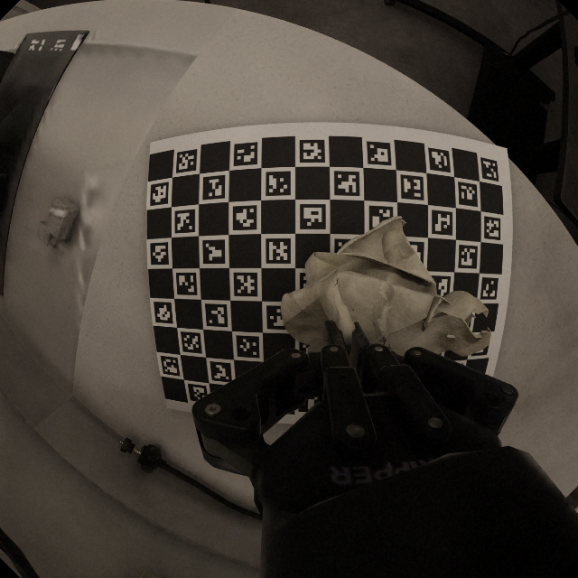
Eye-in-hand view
Depth reading at the small block at (68, 213)? (Unit: mm) Use a full sentence.
Measured from the camera, the small block at (68, 213) is 246mm away.
what's the gap in depth from the cream cloth at (348, 290) to the spot at (120, 491)
(Unit: mm) Use a full sentence.
Along the optical axis, the spot at (120, 491) is offset behind the cream cloth at (348, 290) by 96mm.
Give an estimate of the distance between the spot at (89, 151) and the cream cloth at (348, 290). (Unit: mm) Use a full sentence.
From the spot at (89, 151) to the cream cloth at (348, 290) it is 341mm.
How far off is the small block at (68, 213) from the spot at (79, 364)? (Unit: mm) Use a full sentence.
Measured in 3D, the distance from the spot at (79, 364) to the small block at (68, 213) is 224mm.
Estimate, in the real 3D scene, the distance from the spot at (120, 491) to the spot at (399, 40). (Unit: mm) Use a full sentence.
The Euclidean distance from the spot at (120, 491) to the spot at (399, 40) measures 1745mm.
What's the as-the-crow-flies distance from the spot at (74, 427) to the spot at (466, 389)? (Unit: mm) Use a full sentence.
The distance from the spot at (74, 427) to the spot at (466, 389) is 499mm.
